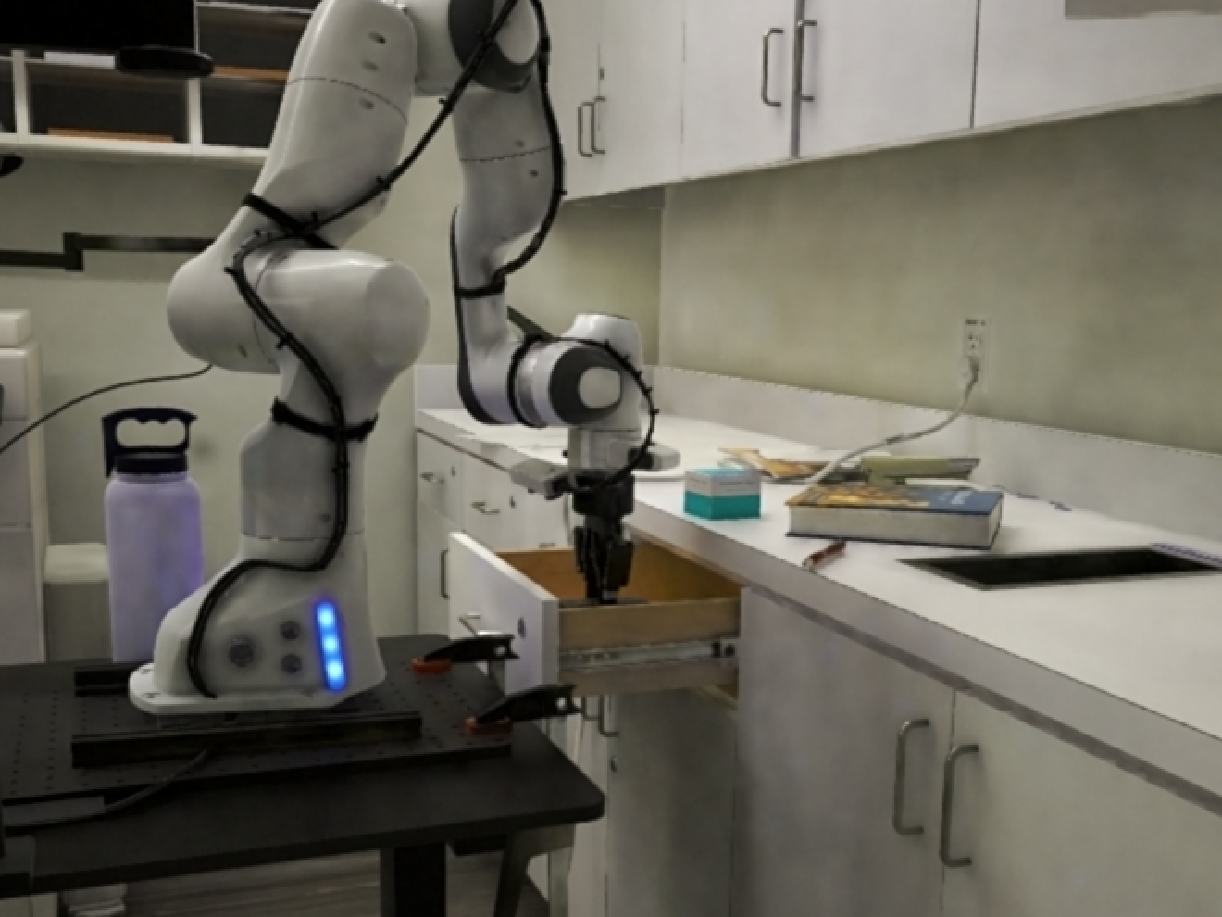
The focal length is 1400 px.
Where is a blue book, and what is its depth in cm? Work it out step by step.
Pixel: (898, 508)
Endpoints: (788, 510), (999, 521)
Span in the image = √((999 − 788)² + (521 − 510)²) = 211 px
Actual span ≈ 24.9 cm
Depth = focal length × actual span ÷ span in the image = 1400 × 24.9 ÷ 211 = 165.2 cm
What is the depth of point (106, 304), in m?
2.943
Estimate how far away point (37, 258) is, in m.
1.863
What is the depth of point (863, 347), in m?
2.526
